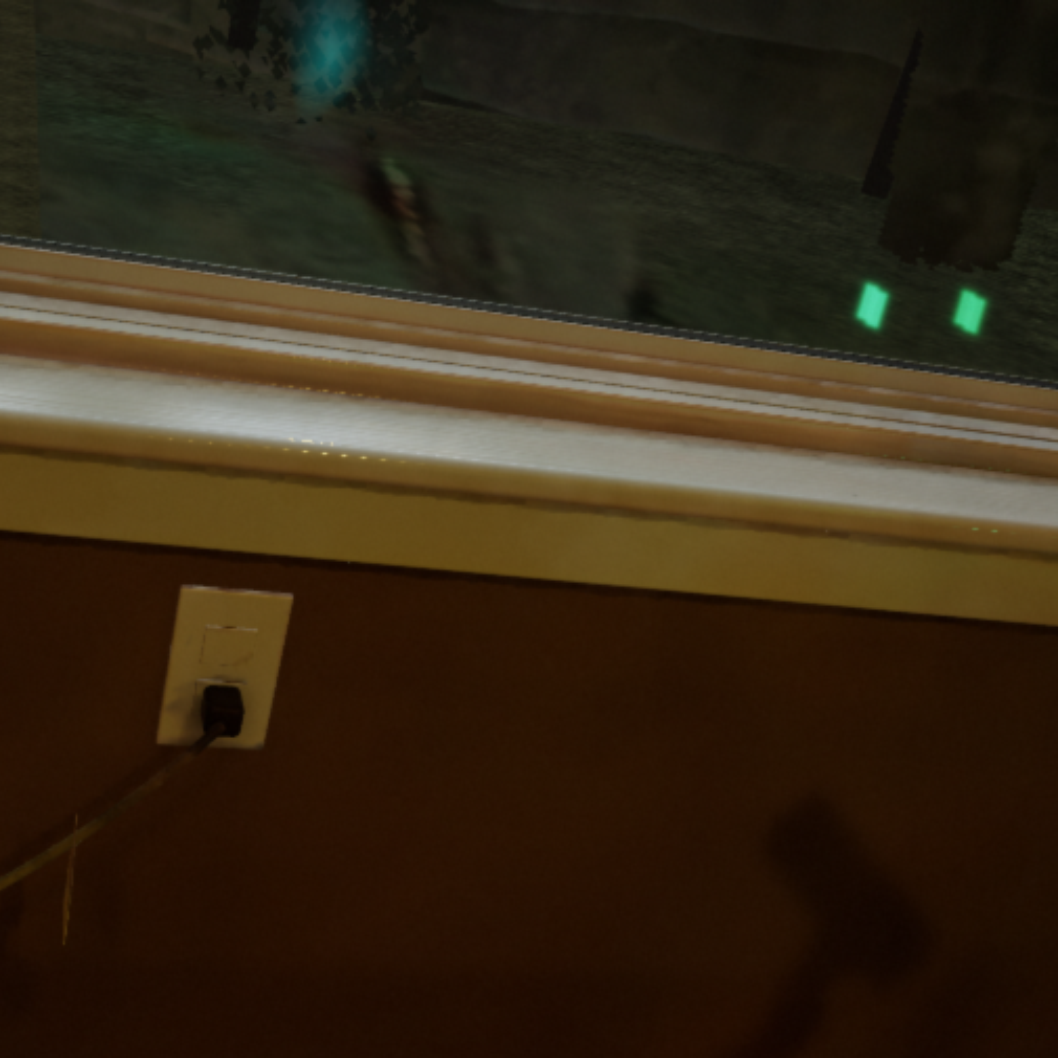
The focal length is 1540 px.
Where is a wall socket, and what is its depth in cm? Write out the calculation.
Location: (225, 637)
Edges: (167, 659), (276, 677)
Span in the image = √((276 - 167)² + (677 - 659)²) = 110 px
Physical span ≈ 7.1 cm
Depth = focal length · physical span / span in the image = 1540 · 7.1 / 110 = 99.4 cm
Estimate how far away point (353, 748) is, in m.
1.039
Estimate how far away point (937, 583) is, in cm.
103.8
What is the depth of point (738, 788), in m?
1.125
